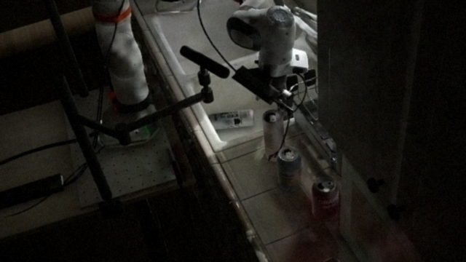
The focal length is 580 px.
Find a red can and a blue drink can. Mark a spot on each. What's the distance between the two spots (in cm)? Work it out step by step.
Red can: pixel (322, 203), depth ≈ 143.1 cm
Blue drink can: pixel (293, 181), depth ≈ 154.3 cm
Offset in the image plane ≈ 7.7 cm
Depth offset = 154.3 − 143.1 = 11.2 cm
Distance = √(offset in the image plane² + depth offset²) = √(7.7² + 11.2²) = 13.6 cm
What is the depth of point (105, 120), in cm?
197.7
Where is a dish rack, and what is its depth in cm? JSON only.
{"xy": [303, 123], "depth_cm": 164.7}
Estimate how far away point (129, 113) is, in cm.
193.0
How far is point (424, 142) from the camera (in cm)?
82.2
